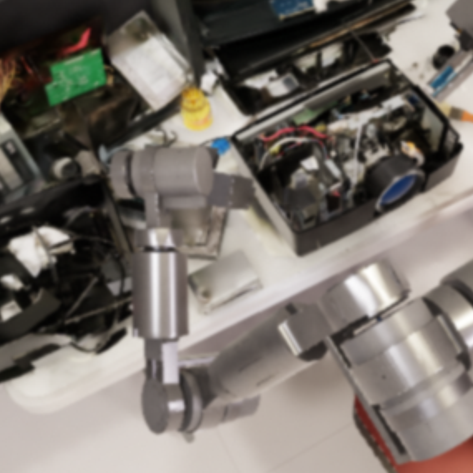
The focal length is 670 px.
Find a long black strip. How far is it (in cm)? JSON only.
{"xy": [324, 43], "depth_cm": 121.3}
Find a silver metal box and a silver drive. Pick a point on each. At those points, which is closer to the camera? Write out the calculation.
Silver metal box: pixel (141, 48), depth: about 118.8 cm
Silver drive: pixel (236, 281), depth: about 105.3 cm
Comparison: 105.3 < 118.8
Closer to the camera: silver drive
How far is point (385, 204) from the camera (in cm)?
111.3
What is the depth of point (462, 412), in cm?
52.2
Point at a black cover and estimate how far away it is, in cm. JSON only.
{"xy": [221, 20], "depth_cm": 119.0}
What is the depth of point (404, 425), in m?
0.53
